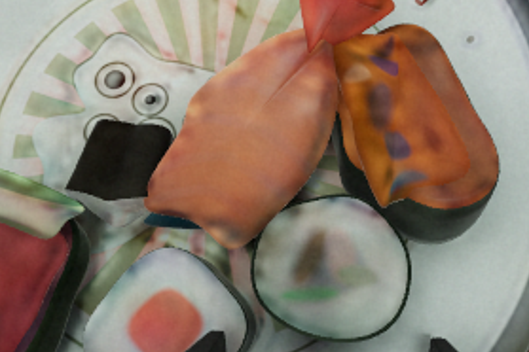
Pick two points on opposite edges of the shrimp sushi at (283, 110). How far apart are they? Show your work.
Real size ~ 3.0 cm
Edge pixels: (227, 66), (327, 145)
Apparent size = sqrt((327 - 227)**2 + (145 - 66)**2) = 127 px
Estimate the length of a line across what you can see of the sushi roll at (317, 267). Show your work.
Real size ~ 3.9 cm
Edge pixels: (250, 267), (411, 267)
Apparent size = 411 - 250 = 161 px
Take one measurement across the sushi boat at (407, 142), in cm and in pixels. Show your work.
Real size ~ 5.2 cm
Edge pixels: (354, 36), (455, 238)
Apparent size = sqrt((455 - 354)**2 + (238 - 36)**2) = 226 px
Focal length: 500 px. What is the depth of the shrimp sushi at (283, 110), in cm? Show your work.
Depth = focal length * real size / apparent size = 500 * 3.0 / 127 = 11.8 cm
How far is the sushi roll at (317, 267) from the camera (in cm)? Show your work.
Depth = focal length * real size / apparent size = 500 * 3.9 / 161 = 12.1 cm
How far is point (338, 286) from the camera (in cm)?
11.5
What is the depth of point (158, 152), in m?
0.12
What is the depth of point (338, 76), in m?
0.12
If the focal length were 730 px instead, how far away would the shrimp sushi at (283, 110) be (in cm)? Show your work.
Depth = focal length * real size / apparent size = 730 * 3.0 / 127 = 17.2 cm
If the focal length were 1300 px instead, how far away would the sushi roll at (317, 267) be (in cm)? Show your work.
Depth = focal length * real size / apparent size = 1300 * 3.9 / 161 = 31.5 cm
